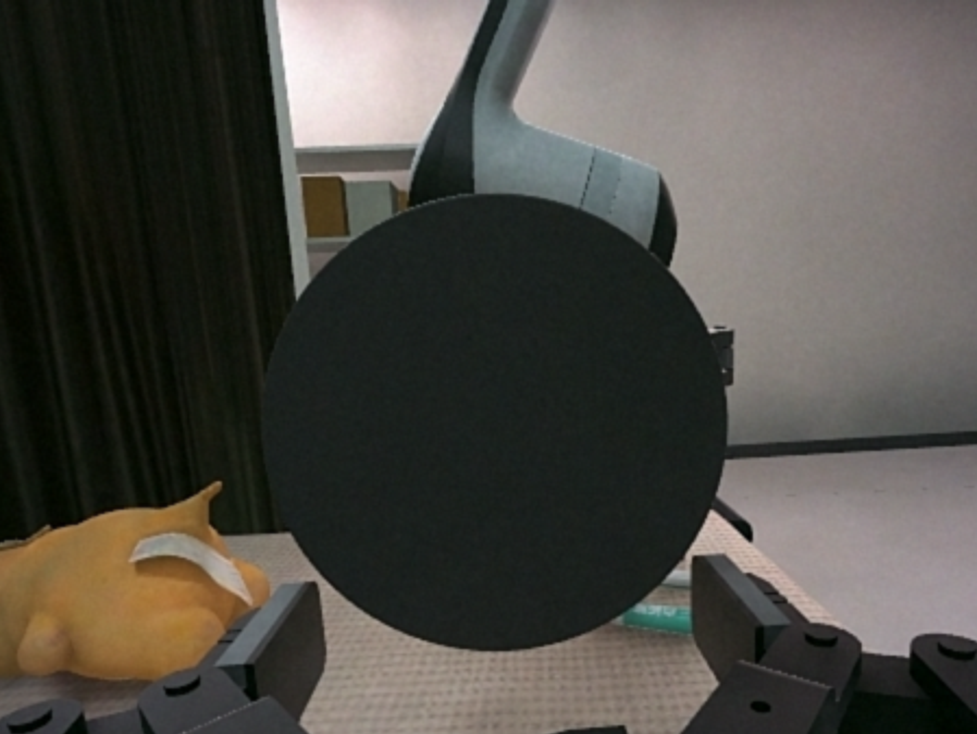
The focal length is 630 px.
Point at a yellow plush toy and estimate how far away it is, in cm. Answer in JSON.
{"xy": [112, 619], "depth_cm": 37.1}
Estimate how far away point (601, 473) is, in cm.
11.5
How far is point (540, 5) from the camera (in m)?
0.372
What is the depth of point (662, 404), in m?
0.114
